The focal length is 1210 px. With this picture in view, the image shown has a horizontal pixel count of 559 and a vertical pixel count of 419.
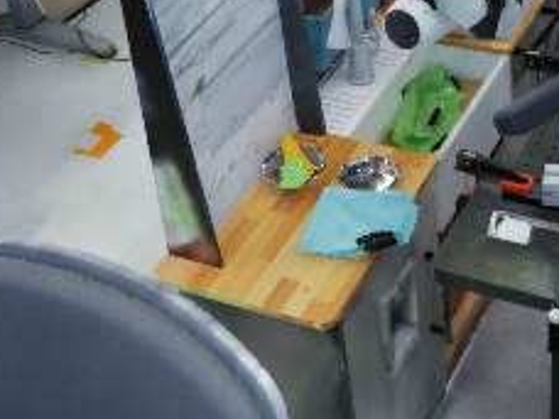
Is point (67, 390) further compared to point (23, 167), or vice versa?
point (23, 167)

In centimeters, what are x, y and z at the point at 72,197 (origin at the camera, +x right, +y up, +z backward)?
(-48.7, 2.9, -287.9)

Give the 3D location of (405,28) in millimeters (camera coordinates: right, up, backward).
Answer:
(197, 283, -1868)

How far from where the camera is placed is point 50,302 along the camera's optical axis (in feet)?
3.696

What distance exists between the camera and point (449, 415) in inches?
87.55

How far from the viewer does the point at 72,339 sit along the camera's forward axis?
3.703 feet

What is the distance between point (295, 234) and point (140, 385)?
0.739m

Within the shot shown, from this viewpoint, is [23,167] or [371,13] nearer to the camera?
[371,13]

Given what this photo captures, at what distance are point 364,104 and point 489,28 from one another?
289 millimetres

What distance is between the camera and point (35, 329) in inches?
45.40

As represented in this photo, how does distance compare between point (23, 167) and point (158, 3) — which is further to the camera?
point (23, 167)

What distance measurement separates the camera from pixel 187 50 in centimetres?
164.9

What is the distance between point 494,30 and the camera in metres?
1.829

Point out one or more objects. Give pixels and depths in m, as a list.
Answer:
- silver container (268, 165): 1.896 m
- blue cloth (344, 231): 1.772 m

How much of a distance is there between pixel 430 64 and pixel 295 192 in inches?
19.48

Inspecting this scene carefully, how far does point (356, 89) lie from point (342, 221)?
14.28 inches

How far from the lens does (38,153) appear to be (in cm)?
303.5

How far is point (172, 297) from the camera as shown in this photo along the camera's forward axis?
1.065 metres
